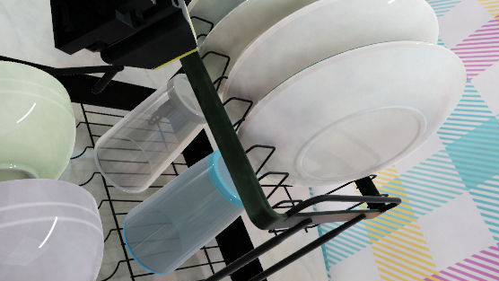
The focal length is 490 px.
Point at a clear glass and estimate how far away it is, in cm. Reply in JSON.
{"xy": [138, 163], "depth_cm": 54.3}
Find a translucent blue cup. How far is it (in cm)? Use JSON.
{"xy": [202, 198], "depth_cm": 47.0}
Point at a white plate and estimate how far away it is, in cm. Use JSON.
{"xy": [323, 105], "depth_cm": 34.9}
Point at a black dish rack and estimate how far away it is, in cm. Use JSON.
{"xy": [243, 279], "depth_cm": 59.3}
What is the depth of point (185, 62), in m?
0.412
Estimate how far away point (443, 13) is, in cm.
92.8
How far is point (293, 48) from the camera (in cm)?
36.5
